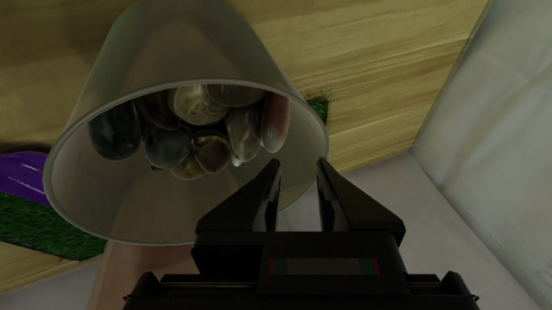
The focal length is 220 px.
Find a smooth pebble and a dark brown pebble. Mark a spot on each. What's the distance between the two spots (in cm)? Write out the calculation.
Smooth pebble: pixel (277, 121), depth ≈ 18.7 cm
Dark brown pebble: pixel (219, 154), depth ≈ 19.7 cm
Offset in the image plane ≈ 5.9 cm
Depth offset = 19.7 - 18.7 = 1.0 cm
Total distance = √(offset in the image plane² + depth offset²) = √(5.9² + 1.0²) = 6.0 cm
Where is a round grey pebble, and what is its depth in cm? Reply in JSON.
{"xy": [175, 142], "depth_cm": 17.9}
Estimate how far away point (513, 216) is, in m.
0.384
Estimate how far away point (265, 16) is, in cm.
23.7
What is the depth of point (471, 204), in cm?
45.7
